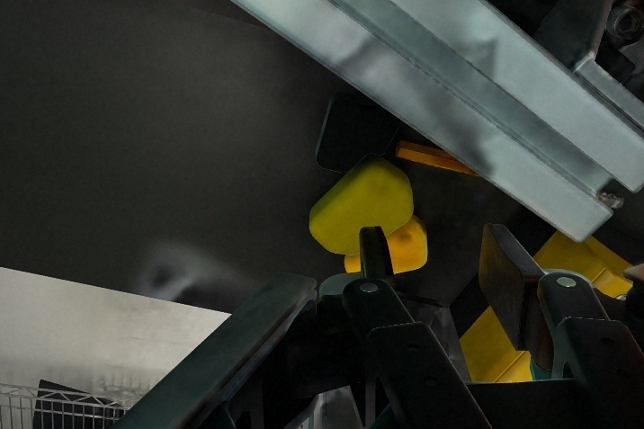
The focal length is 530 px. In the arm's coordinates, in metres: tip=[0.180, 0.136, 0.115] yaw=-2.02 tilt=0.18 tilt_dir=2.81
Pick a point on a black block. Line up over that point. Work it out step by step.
Black block: at (366, 135)
Where the gripper would land: (410, 190)
Offset right in the picture ≈ -0.017 m
Offset up in the picture ≈ 0.023 m
Picture right, in the arm's axes = (cos(yaw), sin(yaw)) = (cos(-2.02), sin(-2.02)) = (-0.434, -0.901)
Picture up, in the arm's axes = (-sin(yaw), cos(yaw)) = (0.901, -0.434)
Move = offset right × picture right + offset up × picture up = -0.017 × (-0.434, -0.901) + 0.023 × (0.901, -0.434) = (0.028, 0.005) m
New position = tip + move = (0.180, 0.136) + (0.028, 0.005) = (0.208, 0.141) m
Length of the move = √(0.028² + 0.005²) = 0.028 m
Lined up before moving (within 0.02 m)? 0.028 ≥ 0.02, so no
